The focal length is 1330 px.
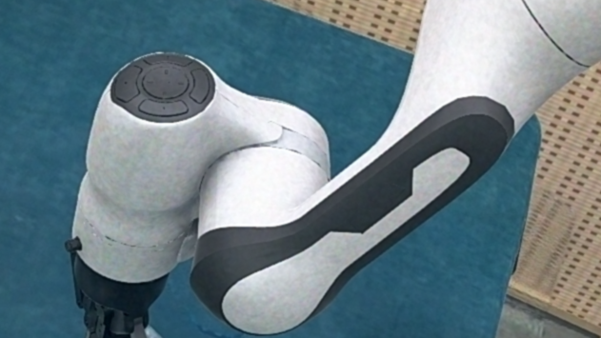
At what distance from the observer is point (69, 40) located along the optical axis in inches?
59.86

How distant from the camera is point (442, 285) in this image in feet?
4.62

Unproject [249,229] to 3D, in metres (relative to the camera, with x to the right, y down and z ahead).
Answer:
(-0.035, 0.041, 0.896)

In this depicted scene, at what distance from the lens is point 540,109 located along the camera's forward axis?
2.03 metres

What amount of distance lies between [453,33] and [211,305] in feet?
0.82

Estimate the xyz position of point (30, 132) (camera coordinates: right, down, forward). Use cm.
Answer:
(-28.6, -3.8, 142.4)

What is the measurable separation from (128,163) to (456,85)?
24.2 centimetres

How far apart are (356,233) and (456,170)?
8.0 cm

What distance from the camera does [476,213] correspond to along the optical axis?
1.48m

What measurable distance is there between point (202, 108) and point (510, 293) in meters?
1.52

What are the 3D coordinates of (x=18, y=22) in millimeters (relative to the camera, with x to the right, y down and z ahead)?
(-318, -165, 1522)

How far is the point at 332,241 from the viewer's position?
34.60 inches

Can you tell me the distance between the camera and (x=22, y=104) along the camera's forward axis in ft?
4.75

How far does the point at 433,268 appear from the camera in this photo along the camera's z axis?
141.9cm

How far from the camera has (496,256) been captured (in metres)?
1.45

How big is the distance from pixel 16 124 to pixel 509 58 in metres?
0.74

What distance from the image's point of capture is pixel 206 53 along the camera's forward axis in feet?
5.09
